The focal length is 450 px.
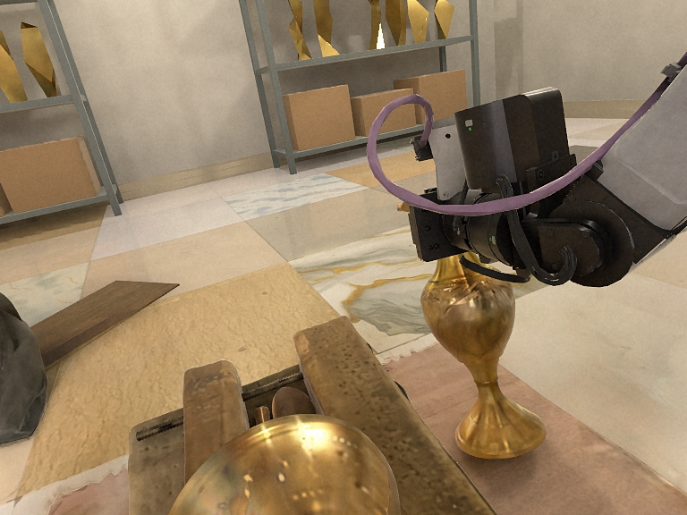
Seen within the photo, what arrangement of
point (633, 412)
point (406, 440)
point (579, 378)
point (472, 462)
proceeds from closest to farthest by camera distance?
1. point (406, 440)
2. point (472, 462)
3. point (633, 412)
4. point (579, 378)

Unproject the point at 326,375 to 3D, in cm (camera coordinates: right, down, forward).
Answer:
(-1.4, 9.6, 36.4)

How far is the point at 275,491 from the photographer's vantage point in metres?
0.16

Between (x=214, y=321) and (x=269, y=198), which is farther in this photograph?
(x=269, y=198)

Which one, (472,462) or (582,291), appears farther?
(582,291)

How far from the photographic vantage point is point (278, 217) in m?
1.86

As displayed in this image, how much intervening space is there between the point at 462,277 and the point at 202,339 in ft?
2.21

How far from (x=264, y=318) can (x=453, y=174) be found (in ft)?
2.40

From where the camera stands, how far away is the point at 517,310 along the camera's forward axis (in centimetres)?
91.5

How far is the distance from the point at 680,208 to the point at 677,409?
0.54 metres

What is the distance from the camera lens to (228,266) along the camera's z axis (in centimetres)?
141.0

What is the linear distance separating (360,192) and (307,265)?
2.629 feet

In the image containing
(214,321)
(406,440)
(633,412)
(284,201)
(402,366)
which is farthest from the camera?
(284,201)

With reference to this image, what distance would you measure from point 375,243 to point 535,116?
1.11 meters

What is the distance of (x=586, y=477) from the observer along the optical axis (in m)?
0.54

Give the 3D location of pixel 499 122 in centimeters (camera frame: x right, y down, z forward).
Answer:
(10.8, -9.4, 31.0)

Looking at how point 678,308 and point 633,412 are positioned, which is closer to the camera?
point 633,412

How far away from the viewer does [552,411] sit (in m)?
0.65

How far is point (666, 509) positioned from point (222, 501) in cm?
55.0

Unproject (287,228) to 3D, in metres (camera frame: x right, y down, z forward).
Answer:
(-0.212, -0.110, 1.695)

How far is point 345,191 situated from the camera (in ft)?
6.87

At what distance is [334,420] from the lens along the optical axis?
192mm

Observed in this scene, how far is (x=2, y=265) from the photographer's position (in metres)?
1.84
